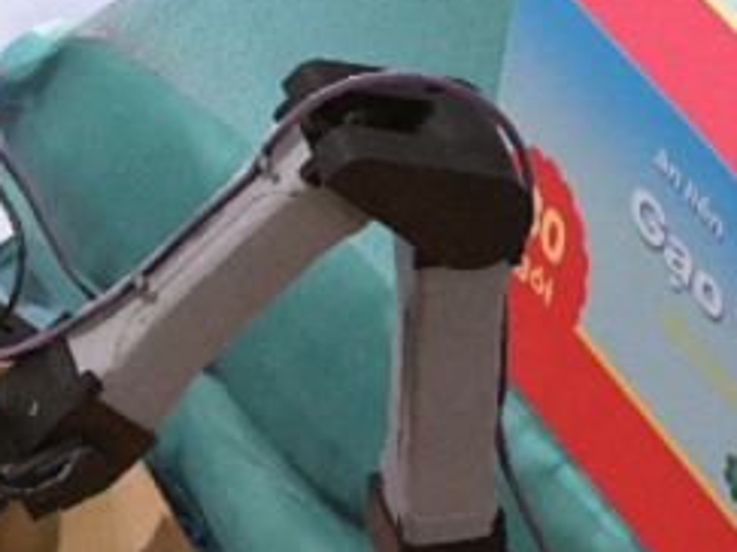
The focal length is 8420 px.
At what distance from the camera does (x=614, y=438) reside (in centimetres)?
487.8

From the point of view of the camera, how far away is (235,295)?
449.2cm

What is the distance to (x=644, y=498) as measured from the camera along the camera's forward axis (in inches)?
191.29

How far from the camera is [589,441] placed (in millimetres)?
4906

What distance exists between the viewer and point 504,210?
4.476 metres

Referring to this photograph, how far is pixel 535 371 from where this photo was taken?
495.0cm

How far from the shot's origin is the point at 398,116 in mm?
4516
